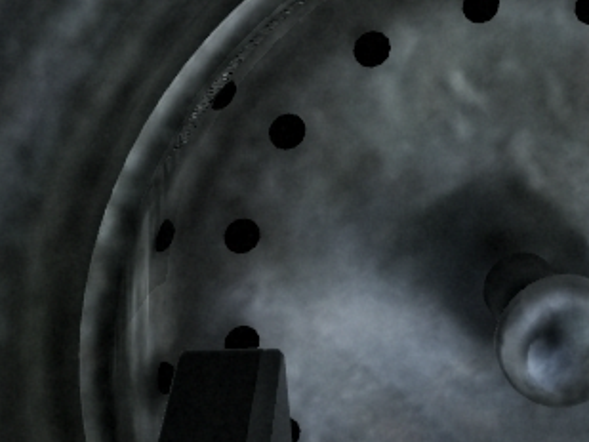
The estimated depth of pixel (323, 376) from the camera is 125 mm.
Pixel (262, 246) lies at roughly 120 mm from the camera.
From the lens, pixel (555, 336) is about 110 mm away.
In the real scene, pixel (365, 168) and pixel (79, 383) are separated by 32 mm, point to point.
